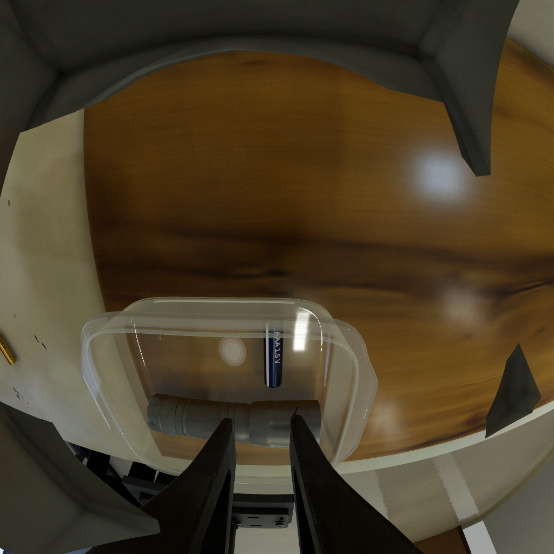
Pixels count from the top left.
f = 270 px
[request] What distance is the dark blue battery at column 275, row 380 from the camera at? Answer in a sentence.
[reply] From where the picture was taken, the dark blue battery at column 275, row 380 is about 0.145 meters away.
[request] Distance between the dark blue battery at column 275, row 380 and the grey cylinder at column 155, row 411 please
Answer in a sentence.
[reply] From the dark blue battery at column 275, row 380 to the grey cylinder at column 155, row 411 it is 0.078 meters.
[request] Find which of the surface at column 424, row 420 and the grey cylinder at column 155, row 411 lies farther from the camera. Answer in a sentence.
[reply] Depth comparison of the surface at column 424, row 420 and the grey cylinder at column 155, row 411: the farther is the surface at column 424, row 420.
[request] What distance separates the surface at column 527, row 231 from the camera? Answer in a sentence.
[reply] The image puts the surface at column 527, row 231 at a depth of 0.127 meters.
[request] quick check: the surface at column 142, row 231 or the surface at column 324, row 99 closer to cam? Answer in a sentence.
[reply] Comparing the surface at column 142, row 231 and the surface at column 324, row 99, the smaller distance from the camera belongs to the surface at column 324, row 99.
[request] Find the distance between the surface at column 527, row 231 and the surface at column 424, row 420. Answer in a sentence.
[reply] The actual distance between the surface at column 527, row 231 and the surface at column 424, row 420 is close to 0.168 meters.
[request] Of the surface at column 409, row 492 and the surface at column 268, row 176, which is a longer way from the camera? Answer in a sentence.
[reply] Comparing the surface at column 268, row 176 and the surface at column 409, row 492, the more distant object is the surface at column 409, row 492.
